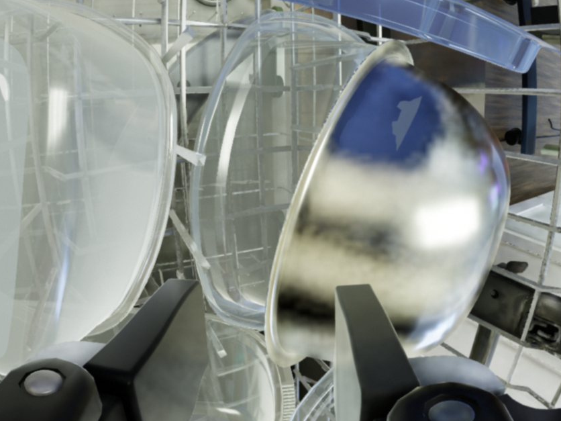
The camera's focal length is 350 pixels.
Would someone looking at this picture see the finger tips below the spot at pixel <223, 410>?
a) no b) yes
a) no
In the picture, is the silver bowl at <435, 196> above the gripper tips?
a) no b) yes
b) yes
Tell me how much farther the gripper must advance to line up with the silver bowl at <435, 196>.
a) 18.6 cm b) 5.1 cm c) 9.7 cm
b) 5.1 cm
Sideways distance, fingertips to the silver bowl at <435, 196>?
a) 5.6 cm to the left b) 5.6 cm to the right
b) 5.6 cm to the right
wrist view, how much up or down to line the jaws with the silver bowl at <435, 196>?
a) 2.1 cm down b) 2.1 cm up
b) 2.1 cm up
